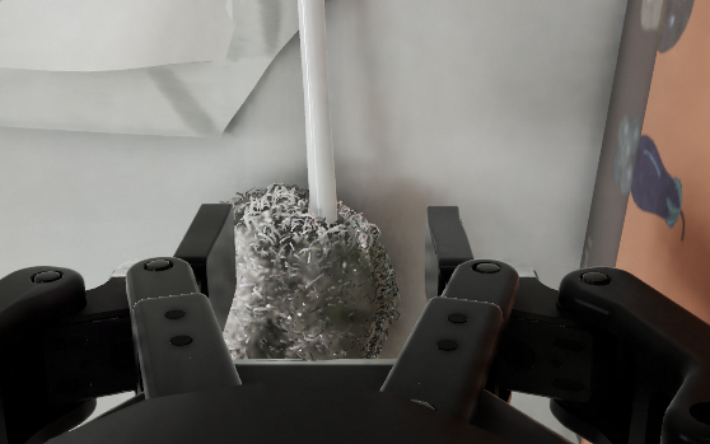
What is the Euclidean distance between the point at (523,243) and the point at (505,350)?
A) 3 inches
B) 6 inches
B
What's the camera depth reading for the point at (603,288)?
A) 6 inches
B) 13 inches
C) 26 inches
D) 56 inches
A
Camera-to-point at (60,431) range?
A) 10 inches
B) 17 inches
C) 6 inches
C
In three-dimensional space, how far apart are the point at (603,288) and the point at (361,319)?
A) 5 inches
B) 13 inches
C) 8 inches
A
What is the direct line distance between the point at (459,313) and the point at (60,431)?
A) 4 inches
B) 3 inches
B
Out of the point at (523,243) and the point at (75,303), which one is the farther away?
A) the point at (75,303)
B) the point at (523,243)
B
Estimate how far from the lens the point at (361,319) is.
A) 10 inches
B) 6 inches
A
